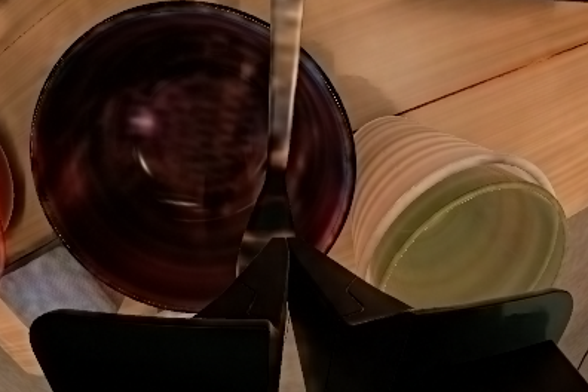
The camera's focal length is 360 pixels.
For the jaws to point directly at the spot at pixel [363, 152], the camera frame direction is up.
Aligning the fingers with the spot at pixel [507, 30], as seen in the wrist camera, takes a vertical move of 94 millimeters up.
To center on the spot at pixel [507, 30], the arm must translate right.
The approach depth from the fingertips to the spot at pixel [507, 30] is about 97 millimeters.
